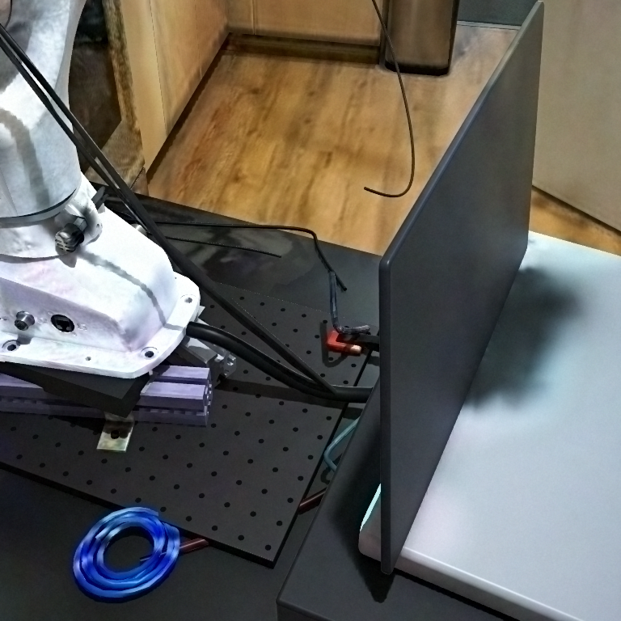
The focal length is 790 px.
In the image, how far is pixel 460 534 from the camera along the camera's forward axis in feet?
1.885

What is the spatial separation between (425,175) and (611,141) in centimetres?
58.6

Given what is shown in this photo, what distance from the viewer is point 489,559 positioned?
0.561m

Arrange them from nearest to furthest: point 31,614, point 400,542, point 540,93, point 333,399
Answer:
1. point 400,542
2. point 31,614
3. point 333,399
4. point 540,93

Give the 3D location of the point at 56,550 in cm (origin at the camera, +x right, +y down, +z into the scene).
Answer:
(-22.2, 20.9, 69.2)

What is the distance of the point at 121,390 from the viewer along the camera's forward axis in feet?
2.369

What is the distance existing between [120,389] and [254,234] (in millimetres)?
356

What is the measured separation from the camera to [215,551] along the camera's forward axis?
69.3cm

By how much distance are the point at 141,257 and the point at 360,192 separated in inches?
71.27

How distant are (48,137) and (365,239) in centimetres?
171.3

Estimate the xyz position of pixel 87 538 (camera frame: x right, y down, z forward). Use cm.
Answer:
(-19.2, 19.7, 68.2)

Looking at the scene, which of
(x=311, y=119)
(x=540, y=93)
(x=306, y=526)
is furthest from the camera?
(x=311, y=119)

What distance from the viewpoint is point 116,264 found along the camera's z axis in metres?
0.727

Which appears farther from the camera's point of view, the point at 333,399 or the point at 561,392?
the point at 333,399

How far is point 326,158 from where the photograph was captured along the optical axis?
2637 mm

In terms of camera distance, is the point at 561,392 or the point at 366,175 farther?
the point at 366,175

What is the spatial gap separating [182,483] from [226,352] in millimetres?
141

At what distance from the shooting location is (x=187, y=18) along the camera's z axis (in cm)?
255.4

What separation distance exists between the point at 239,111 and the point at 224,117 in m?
0.067

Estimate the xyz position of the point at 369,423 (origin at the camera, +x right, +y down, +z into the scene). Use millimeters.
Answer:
(50, 97, 681)

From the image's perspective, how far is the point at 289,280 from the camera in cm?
95.5

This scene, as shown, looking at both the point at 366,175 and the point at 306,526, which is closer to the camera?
the point at 306,526

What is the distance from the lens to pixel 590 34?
6.971ft
